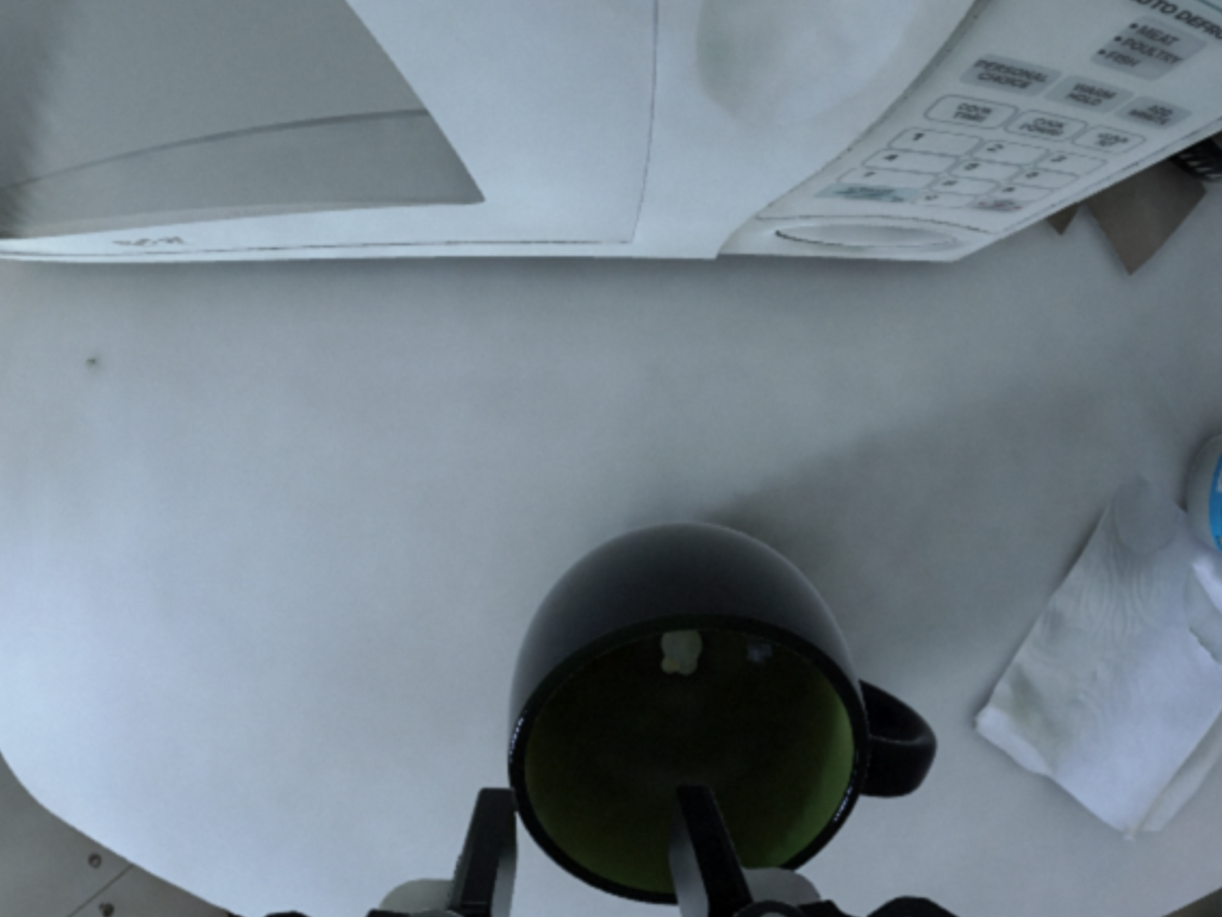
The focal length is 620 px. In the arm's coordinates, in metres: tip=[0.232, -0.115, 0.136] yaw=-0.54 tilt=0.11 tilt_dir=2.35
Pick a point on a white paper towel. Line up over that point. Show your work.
White paper towel: at (1180, 618)
Going straight down, the gripper lands at: (621, 629)
Gap right in the picture ≈ 0.283 m
Gap up in the picture ≈ -0.018 m
Picture right, in the arm's axes = (cos(yaw), sin(yaw)) = (cos(-0.54), sin(-0.54)) = (0.858, -0.514)
Picture up, in the arm's axes = (-sin(yaw), cos(yaw)) = (0.514, 0.858)
Move = gap right · picture right + gap up · picture up = 0.283 · (0.858, -0.514) + (-0.018) · (0.514, 0.858) = (0.234, -0.161) m
Goal = tip + move = (0.232, -0.115) + (0.234, -0.161) = (0.466, -0.276) m
Distance to move = √(0.234² + (-0.161)²) = 0.284 m
Lined up before the move (within 0.02 m)? 0.284 ≥ 0.02, so no
